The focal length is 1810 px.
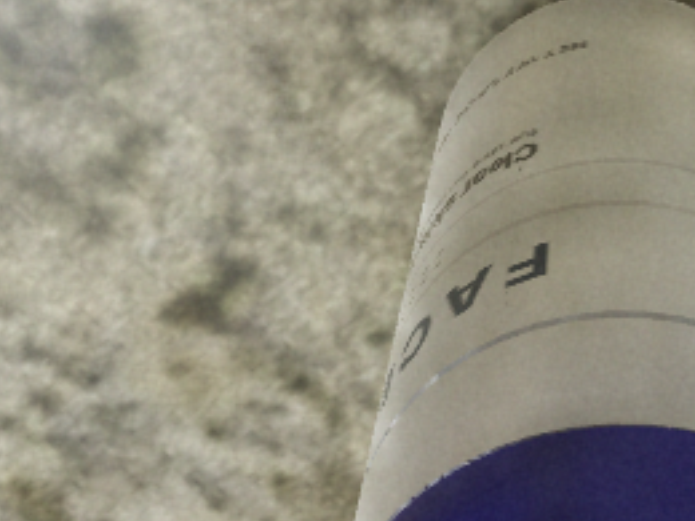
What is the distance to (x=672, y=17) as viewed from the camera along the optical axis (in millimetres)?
170

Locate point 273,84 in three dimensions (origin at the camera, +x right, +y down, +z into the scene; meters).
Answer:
(-0.007, -0.018, 0.186)

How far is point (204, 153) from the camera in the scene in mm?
191

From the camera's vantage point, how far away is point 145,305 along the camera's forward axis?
19.9 cm

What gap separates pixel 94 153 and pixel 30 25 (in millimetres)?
15

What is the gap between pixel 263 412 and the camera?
0.203 metres

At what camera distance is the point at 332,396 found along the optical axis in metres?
0.202

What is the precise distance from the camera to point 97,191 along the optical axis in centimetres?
19.4

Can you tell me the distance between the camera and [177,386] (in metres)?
0.203

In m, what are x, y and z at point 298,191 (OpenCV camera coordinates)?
(-0.005, -0.007, 0.191)

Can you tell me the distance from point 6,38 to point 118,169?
17 millimetres

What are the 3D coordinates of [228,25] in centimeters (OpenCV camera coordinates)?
(-1.2, -2.3, 18.4)

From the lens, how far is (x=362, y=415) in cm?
20.2

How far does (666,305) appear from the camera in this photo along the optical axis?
11.6 cm
